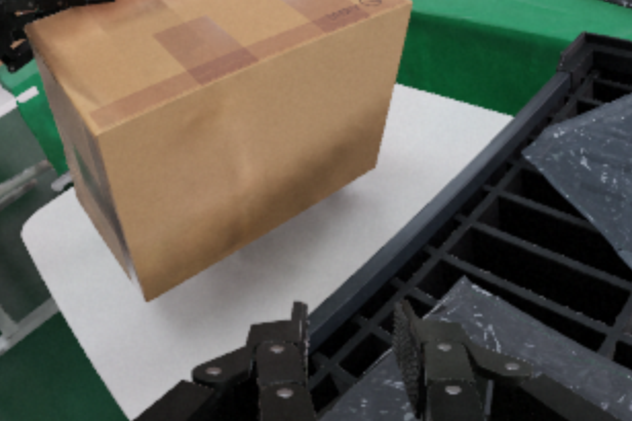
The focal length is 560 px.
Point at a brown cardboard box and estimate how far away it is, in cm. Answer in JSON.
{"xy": [179, 140], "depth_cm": 40.4}
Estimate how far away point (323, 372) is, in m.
0.332
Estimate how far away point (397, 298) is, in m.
0.368
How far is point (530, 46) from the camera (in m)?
0.992
